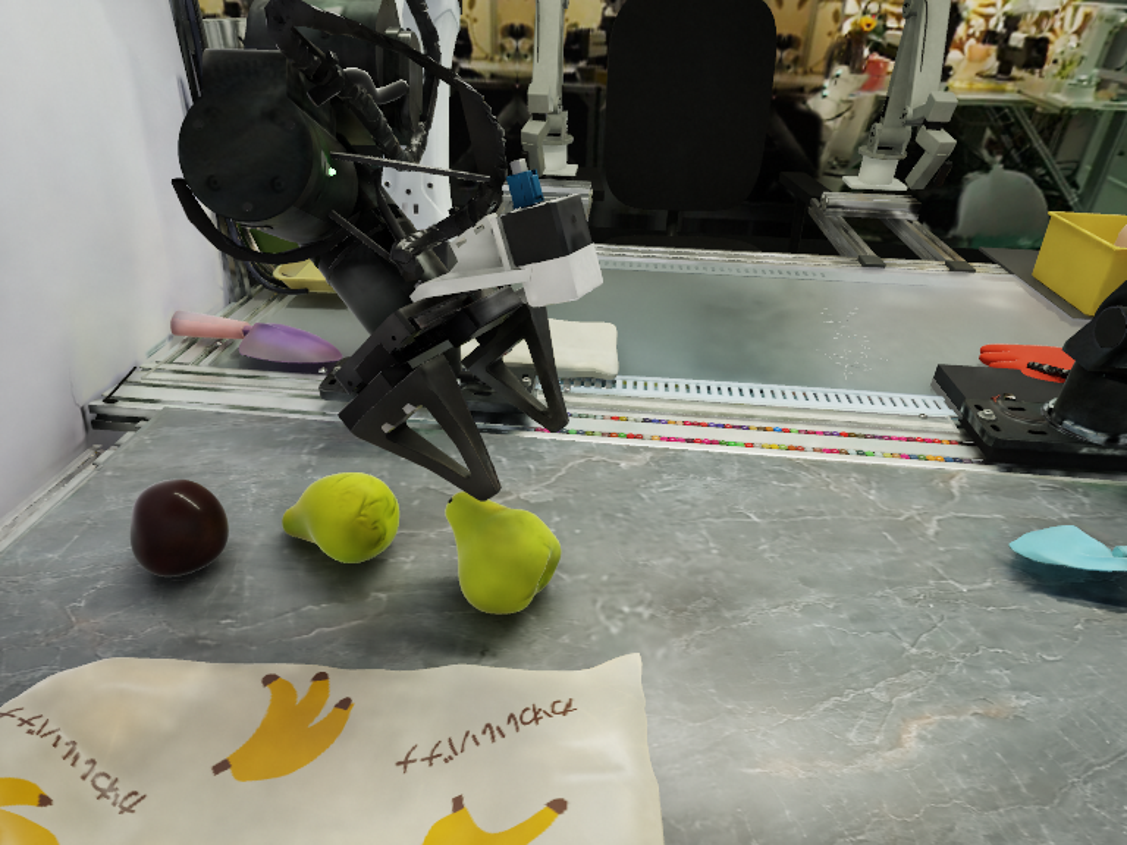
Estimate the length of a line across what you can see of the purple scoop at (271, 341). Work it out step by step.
Actual span ≈ 19.7 cm
Edges: (170, 327), (338, 351)
Span in pixels = sqrt((338 - 170)^2 + (351 - 327)^2) = 170 px
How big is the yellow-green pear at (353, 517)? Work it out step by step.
Actual span ≈ 6.9 cm
Edges: (305, 491), (393, 539)
Span in pixels = sqrt((393 - 305)^2 + (539 - 491)^2) = 100 px
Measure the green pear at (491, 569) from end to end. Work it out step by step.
Actual span ≈ 6.6 cm
Edges: (479, 610), (510, 508)
Span in pixels = sqrt((510 - 479)^2 + (610 - 508)^2) = 107 px
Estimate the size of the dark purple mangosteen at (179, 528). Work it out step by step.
Actual span ≈ 6.2 cm
Edges: (179, 480), (179, 574)
Span in pixels = 574 - 480 = 94 px
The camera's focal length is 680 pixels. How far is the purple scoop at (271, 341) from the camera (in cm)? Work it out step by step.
Distance = focal length * actual span / span in pixels = 680 * 19.7 / 170 = 78.8 cm
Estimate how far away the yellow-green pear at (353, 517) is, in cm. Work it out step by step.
Distance = focal length * actual span / span in pixels = 680 * 6.9 / 100 = 46.9 cm
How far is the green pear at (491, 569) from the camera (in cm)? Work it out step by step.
Distance = focal length * actual span / span in pixels = 680 * 6.6 / 107 = 41.9 cm
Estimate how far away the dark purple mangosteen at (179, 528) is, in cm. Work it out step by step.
Distance = focal length * actual span / span in pixels = 680 * 6.2 / 94 = 44.9 cm
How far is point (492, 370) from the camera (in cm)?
43.4
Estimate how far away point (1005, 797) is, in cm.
35.3
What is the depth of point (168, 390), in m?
0.684
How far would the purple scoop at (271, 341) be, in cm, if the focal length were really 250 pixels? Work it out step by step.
Distance = focal length * actual span / span in pixels = 250 * 19.7 / 170 = 29.0 cm
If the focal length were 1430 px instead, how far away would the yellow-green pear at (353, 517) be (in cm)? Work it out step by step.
Distance = focal length * actual span / span in pixels = 1430 * 6.9 / 100 = 98.7 cm
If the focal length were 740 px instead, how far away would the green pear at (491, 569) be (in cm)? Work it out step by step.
Distance = focal length * actual span / span in pixels = 740 * 6.6 / 107 = 45.6 cm
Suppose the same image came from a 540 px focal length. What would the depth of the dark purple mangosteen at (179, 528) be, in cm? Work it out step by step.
Distance = focal length * actual span / span in pixels = 540 * 6.2 / 94 = 35.6 cm
